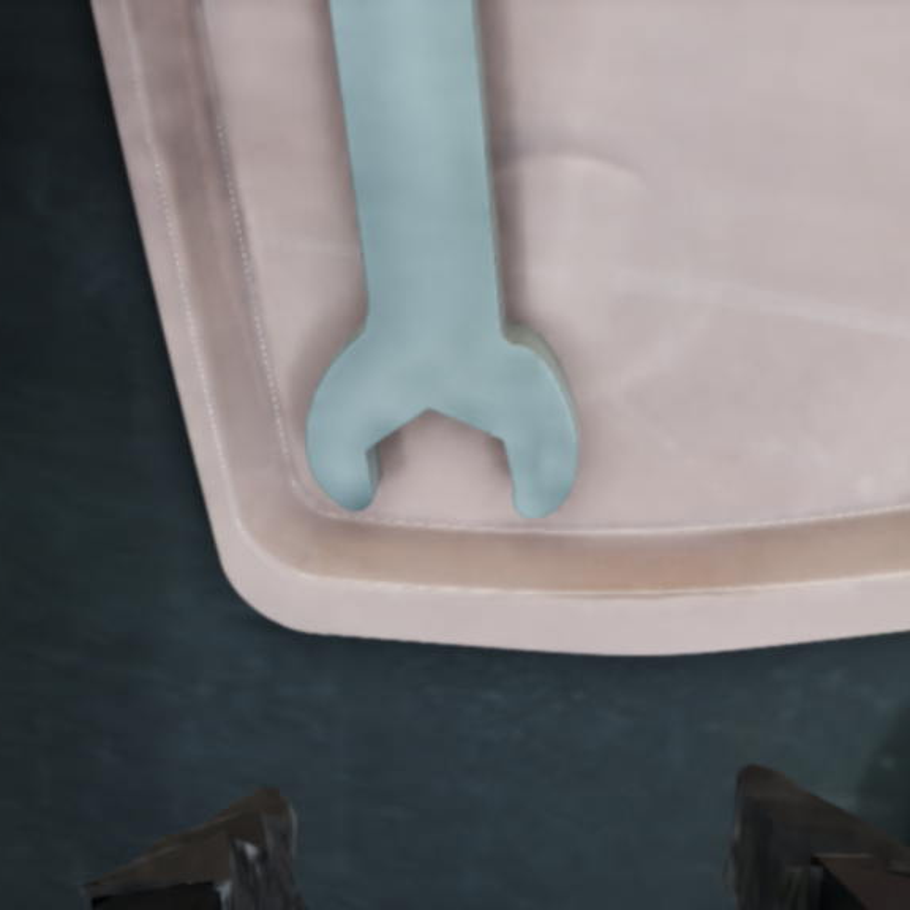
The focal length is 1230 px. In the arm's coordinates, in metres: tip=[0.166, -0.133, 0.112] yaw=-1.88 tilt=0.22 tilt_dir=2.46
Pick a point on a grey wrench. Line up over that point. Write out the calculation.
Grey wrench: at (433, 133)
Going straight down, the gripper lands at: (548, 533)
Error right in the picture ≈ -0.017 m
Error up in the picture ≈ 0.071 m
Picture right, in the arm's axes = (cos(yaw), sin(yaw)) = (cos(-1.88), sin(-1.88)) = (-0.304, -0.953)
Picture up, in the arm's axes = (-sin(yaw), cos(yaw)) = (0.953, -0.304)
Move = error right × picture right + error up × picture up = -0.017 × (-0.304, -0.953) + 0.071 × (0.953, -0.304) = (0.073, -0.005) m
New position = tip + move = (0.166, -0.133) + (0.073, -0.005) = (0.239, -0.138) m
Distance to move = √(0.073² + (-0.005)²) = 0.073 m
Lined up before moving (within 0.02 m)? 0.073 ≥ 0.02, so no
